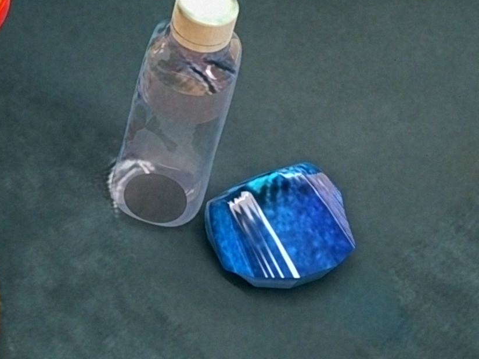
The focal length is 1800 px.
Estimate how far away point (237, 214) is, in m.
1.115
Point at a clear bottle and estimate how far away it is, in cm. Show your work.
Pixel: (173, 162)
Edge pixels: (130, 110), (220, 135)
Apparent size = √((220 − 130)² + (135 − 110)²) = 93 px
Physical size ≈ 5.7 cm
Distance from the camera = focal length × physical size / apparent size = 1800 × 5.7 / 93 = 110.3 cm
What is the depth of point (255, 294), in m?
1.120
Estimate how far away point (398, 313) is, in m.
1.130
